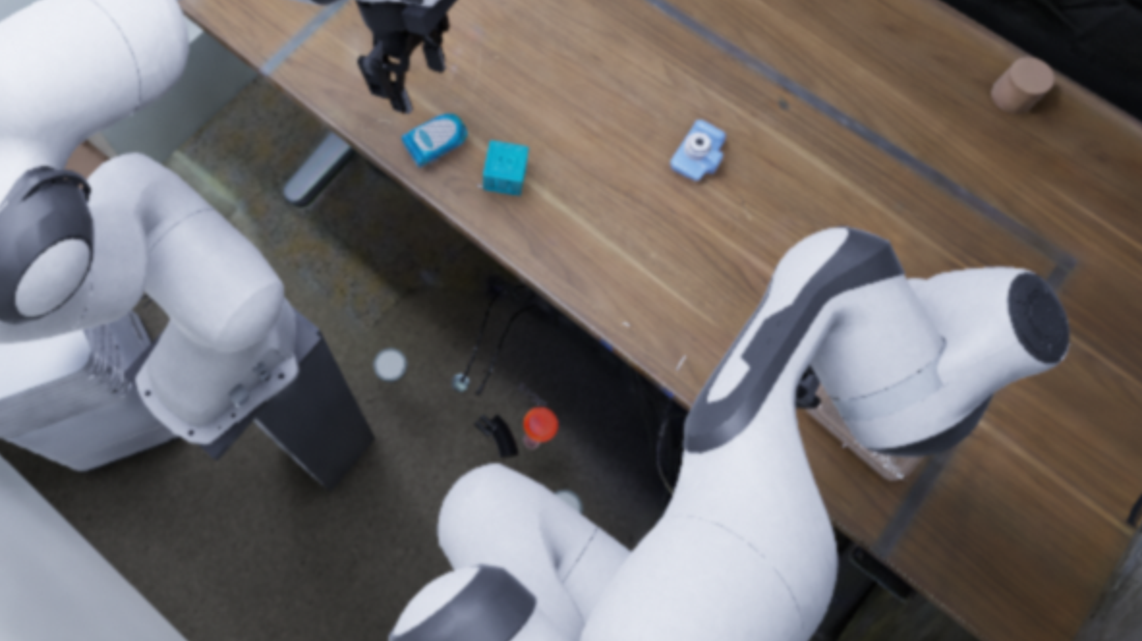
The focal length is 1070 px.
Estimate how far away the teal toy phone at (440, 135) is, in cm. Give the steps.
Real span: about 8.8 cm
Edges: (409, 153), (463, 124)
Span in pixels = sqrt((463 - 409)^2 + (153 - 124)^2) = 61 px
Distance = focal length * real span / span in pixels = 1070 * 8.8 / 61 = 154.4 cm
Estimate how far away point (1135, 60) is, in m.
1.561
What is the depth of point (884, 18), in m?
1.600
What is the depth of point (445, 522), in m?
0.982
